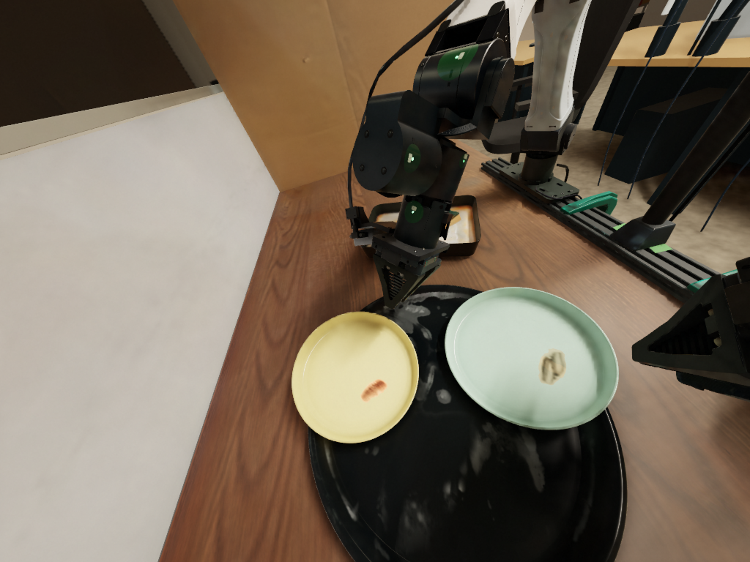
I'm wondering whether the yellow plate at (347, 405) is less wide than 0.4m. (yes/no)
Yes.

